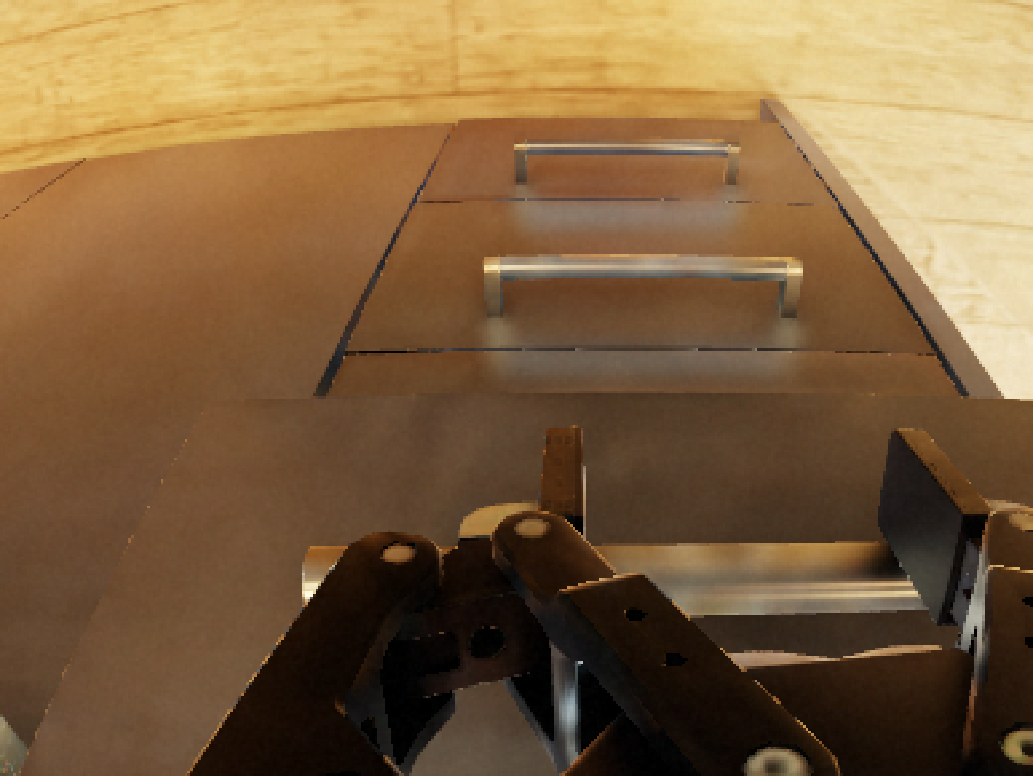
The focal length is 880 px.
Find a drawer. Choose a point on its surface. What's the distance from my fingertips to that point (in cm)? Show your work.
Where the fingertips would meet: at (733, 464), depth ≈ 17.3 cm
Drawer: at (761, 260), depth ≈ 45.3 cm
Forward = object depth - fingertip depth = 45.3 - 17.3 = 28.0 cm
Right of the fingertips ≈ 5.9 cm
Down from the fingertips ≈ -12.2 cm
Distance = √(forward² + right² + down²) = √(28.0² + 5.9² + (-12.2)²) = 31.1 cm
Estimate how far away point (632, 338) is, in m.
0.450
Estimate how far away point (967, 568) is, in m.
0.133
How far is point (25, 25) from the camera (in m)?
0.768
